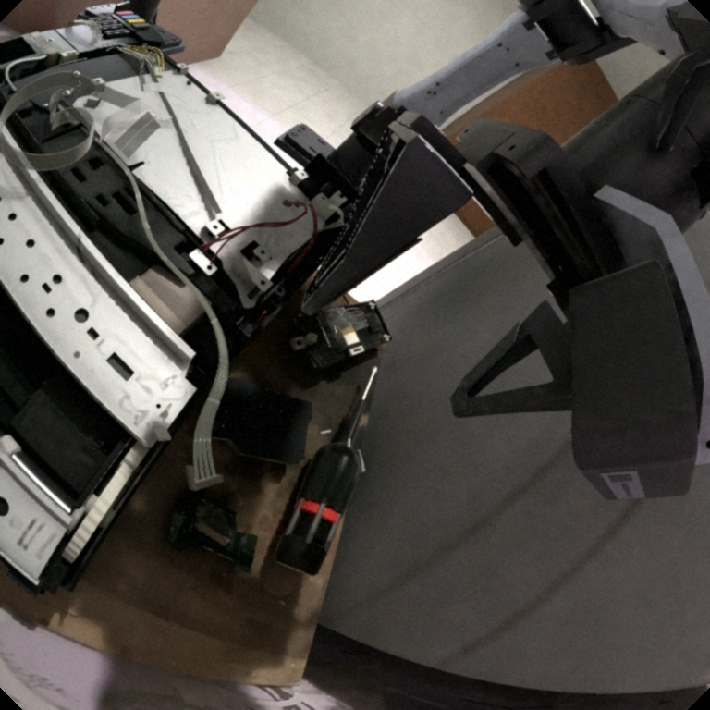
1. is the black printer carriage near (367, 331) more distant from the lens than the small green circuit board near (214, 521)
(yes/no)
Yes
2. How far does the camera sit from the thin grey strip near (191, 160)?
I'd say 19.9 cm.
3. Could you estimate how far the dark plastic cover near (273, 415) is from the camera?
Close to 25.2 cm.
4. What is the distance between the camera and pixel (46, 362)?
The camera is 12.6 cm from pixel (46, 362).
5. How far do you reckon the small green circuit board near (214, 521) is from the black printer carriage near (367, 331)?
I'd say 24.1 cm.
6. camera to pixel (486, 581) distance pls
Around 16.9 cm.
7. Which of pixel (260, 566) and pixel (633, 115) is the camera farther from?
It would be pixel (260, 566).
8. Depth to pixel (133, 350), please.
About 15.0 cm from the camera.
